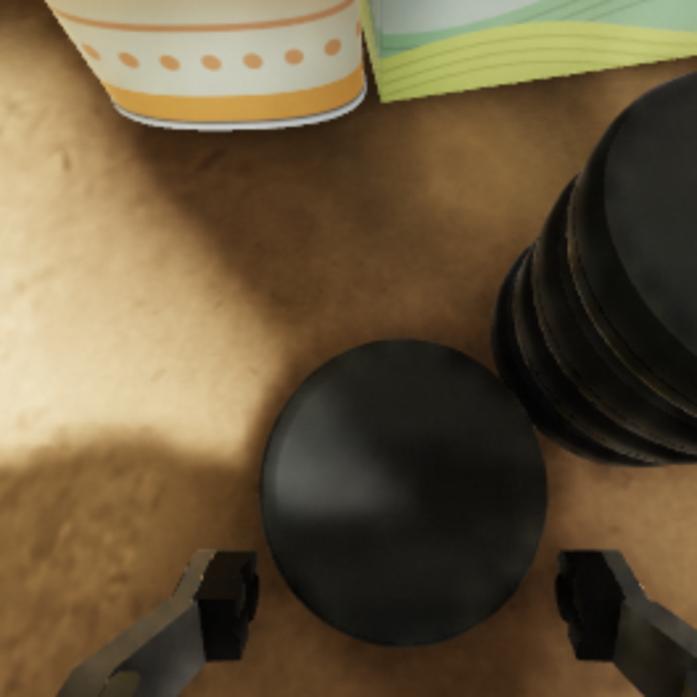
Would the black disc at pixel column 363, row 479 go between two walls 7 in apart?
yes
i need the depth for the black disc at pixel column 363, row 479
12.9 cm
